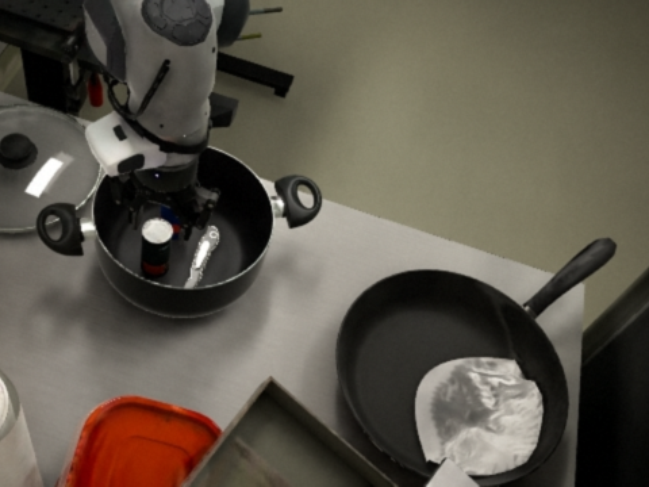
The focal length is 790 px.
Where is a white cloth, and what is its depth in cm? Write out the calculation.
Location: (498, 421)
Endpoints: (415, 415), (541, 415)
Size in pixels = 541 - 415 = 126 px
True size ≈ 16.8 cm
Depth = focal length · true size / size in pixels = 790 · 16.8 / 126 = 105.3 cm
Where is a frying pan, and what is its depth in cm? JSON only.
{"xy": [414, 321], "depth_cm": 112.1}
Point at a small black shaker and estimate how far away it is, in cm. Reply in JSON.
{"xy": [160, 234], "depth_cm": 104.1}
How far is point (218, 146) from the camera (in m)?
2.485
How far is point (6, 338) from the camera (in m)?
1.025
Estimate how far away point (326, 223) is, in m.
1.204
